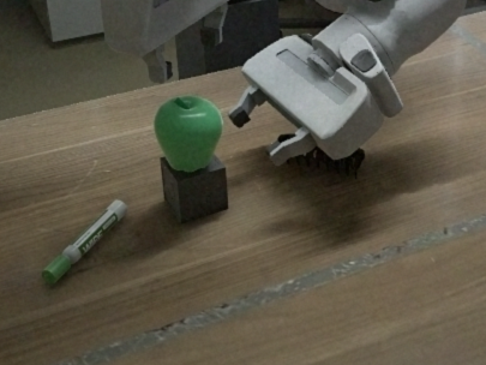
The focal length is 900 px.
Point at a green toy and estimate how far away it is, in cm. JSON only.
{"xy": [202, 123], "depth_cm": 91.2}
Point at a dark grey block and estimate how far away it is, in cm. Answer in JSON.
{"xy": [208, 198], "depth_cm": 96.0}
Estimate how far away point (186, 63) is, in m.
1.597
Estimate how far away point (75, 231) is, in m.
0.947
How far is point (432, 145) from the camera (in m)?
1.089
